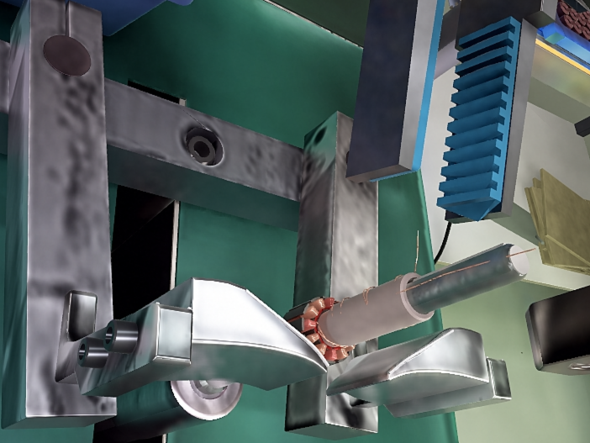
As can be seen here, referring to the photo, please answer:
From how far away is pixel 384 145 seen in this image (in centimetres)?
13.0

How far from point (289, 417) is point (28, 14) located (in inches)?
6.23

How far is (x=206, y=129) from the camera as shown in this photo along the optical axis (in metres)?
0.254

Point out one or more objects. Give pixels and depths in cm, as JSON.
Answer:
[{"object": "sleeve", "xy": [366, 323], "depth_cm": 14.4}]

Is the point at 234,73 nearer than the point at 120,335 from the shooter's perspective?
No

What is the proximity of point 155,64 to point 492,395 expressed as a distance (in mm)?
225

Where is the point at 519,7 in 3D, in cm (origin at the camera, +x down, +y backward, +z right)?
(-5.3, -15.5, 5.5)

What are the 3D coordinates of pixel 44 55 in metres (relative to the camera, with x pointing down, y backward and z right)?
(-0.051, -0.194, -0.077)

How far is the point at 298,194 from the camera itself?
0.890 ft

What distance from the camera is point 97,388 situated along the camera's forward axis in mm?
137

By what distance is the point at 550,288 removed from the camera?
6.039 ft

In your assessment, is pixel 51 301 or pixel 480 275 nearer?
pixel 480 275

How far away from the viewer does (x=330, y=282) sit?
23.1 centimetres

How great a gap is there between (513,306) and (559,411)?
291 mm

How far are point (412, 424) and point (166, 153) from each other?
19.2cm

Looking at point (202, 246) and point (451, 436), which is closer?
point (202, 246)

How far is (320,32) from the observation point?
40.4 cm

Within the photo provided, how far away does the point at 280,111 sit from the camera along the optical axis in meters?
0.355
